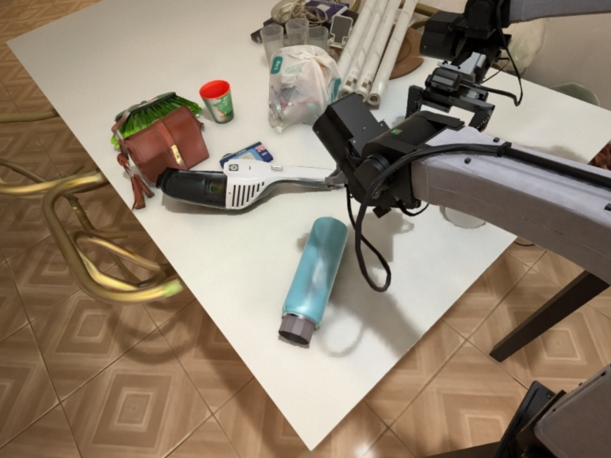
What is the direct line distance between the brown leather handbag at (178, 140) and the light blue water bottle at (322, 236)? Answer in millimetres. Digits only.

462

Could you figure out which of the brown leather handbag at (178, 140) and the long white marbled tubes at (403, 27) is farther away?

long white marbled tubes

Which is the more faraway one, the spot at pixel (104, 111) or the spot at pixel (304, 206)?

spot at pixel (104, 111)

Please determine how far apart the spot at pixel (153, 376) and the long white marbled tubes at (403, 27) are. Answer in millimetres. Digits only.

1508

Which of the light blue water bottle at (322, 236) and the spot at pixel (95, 238) is at the front, depth-wise?

light blue water bottle at (322, 236)

